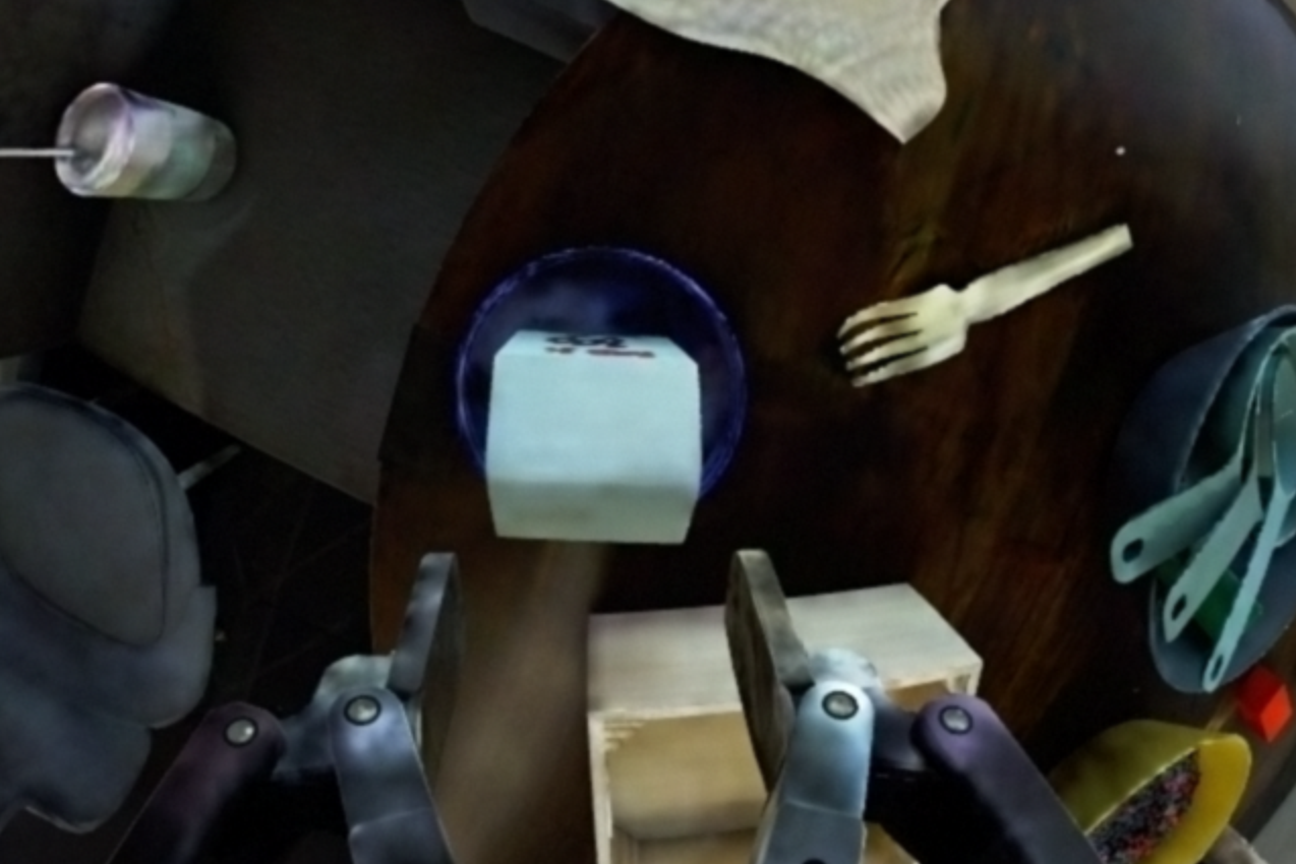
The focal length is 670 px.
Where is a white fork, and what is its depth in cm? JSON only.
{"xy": [989, 293], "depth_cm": 21.5}
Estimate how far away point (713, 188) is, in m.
0.213
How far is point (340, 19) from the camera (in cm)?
83.5
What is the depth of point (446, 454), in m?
0.233
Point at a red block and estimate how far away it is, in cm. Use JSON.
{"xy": [1272, 704], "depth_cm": 24.3}
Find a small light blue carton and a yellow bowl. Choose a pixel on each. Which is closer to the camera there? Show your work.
Small light blue carton: pixel (586, 421), depth ≈ 16.0 cm
Yellow bowl: pixel (1097, 795), depth ≈ 21.7 cm
Compare the depths: 16.0 < 21.7
Answer: small light blue carton
